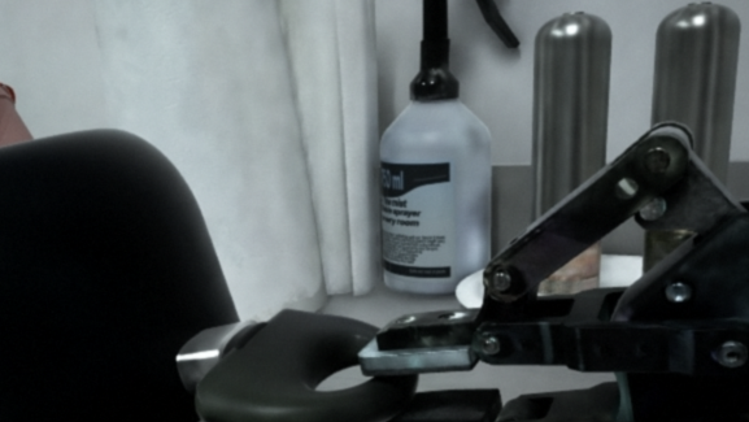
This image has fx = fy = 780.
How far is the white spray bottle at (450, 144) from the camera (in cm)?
65.4
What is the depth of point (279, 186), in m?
0.603
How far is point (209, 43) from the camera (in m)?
0.551
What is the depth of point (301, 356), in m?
0.253
